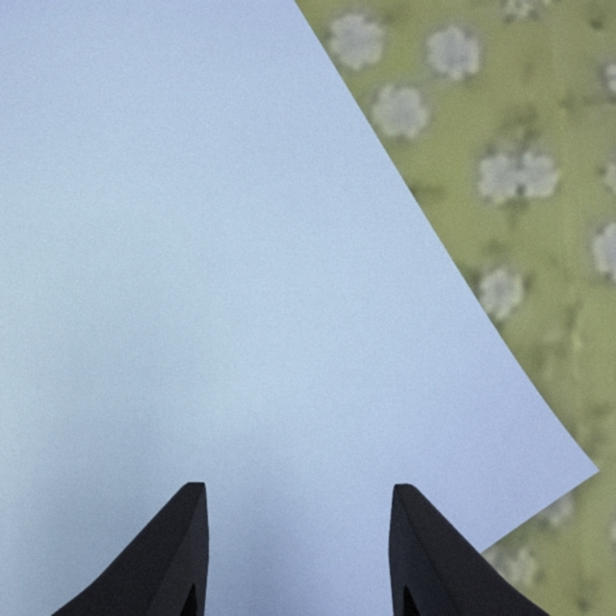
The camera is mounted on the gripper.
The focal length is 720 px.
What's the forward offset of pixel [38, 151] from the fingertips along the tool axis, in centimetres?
Approximately 16.3 cm.
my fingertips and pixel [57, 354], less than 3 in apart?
No.
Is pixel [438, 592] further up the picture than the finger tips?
No.
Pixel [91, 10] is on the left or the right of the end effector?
Left, I think.
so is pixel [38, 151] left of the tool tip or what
Yes.
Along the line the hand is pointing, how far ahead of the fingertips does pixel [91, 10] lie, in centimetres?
Pixel [91, 10]: 19.8 cm.
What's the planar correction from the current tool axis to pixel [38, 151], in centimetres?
Move the gripper 8.9 cm left and 1.5 cm up.
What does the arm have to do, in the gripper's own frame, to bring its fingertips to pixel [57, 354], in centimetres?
In the end effector's own frame, reaching pixel [57, 354] takes a move of 8.0 cm left, 4.2 cm down and 12.1 cm forward.
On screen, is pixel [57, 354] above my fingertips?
Yes.
